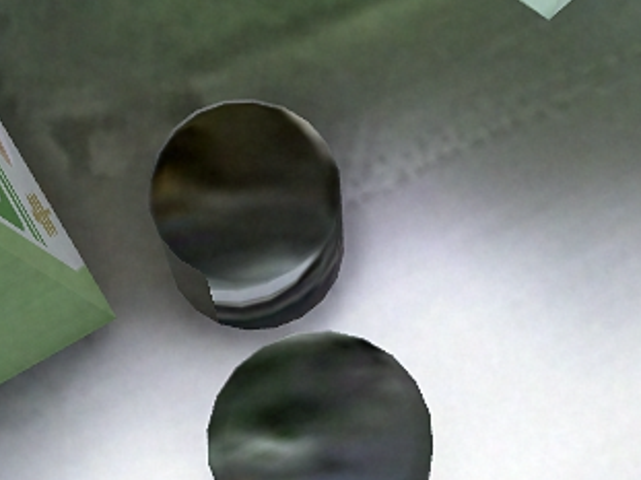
Q1. please estimate depth for the surface at 211,182
Give it in inches. No need to be exact.
A1. 14 in

Q2. please estimate depth for the surface at 60,219
Give it in inches. No need to be exact.
A2. 16 in

Q3. please estimate depth for the surface at 184,180
Give it in inches. No need to be exact.
A3. 14 in

Q4. please estimate depth for the surface at 215,21
Give it in inches. No need to be exact.
A4. 17 in

Q5. please estimate depth for the small dark jar at 314,464
Give it in inches. No need to be exact.
A5. 13 in

Q6. please estimate depth for the surface at 281,56
Give it in inches. No need to be exact.
A6. 16 in

